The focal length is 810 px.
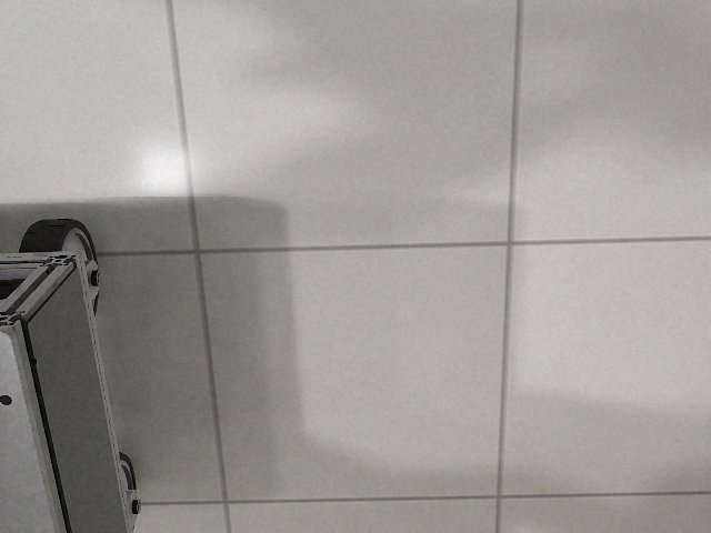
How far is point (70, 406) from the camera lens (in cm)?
73.1

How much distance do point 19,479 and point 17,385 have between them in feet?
0.295

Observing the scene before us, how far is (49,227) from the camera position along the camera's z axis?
92.9cm

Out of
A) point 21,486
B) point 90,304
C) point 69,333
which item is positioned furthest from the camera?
point 90,304

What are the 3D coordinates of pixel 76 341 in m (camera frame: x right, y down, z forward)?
(-0.259, 0.069, 0.750)

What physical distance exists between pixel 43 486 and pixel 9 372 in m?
0.109

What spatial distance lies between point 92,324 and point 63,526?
7.63 inches

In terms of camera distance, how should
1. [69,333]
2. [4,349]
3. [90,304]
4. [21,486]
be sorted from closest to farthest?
[4,349] < [21,486] < [69,333] < [90,304]

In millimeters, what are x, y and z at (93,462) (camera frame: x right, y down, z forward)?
(-254, 190, 785)

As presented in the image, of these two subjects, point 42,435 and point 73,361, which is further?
point 73,361

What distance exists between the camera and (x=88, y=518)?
76.5 centimetres

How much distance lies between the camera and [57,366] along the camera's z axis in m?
0.704

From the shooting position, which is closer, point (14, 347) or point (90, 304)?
point (14, 347)

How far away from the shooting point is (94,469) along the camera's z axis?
0.787m

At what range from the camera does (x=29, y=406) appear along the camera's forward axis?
65.2cm

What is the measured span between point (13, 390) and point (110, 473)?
0.224 metres

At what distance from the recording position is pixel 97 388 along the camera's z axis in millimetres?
801

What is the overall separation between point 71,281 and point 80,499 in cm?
20.1

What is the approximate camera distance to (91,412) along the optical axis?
30.85 inches

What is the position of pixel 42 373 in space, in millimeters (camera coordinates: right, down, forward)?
(-260, 89, 673)

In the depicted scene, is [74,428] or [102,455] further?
[102,455]

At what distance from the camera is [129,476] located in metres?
1.140

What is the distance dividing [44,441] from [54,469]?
0.124 ft
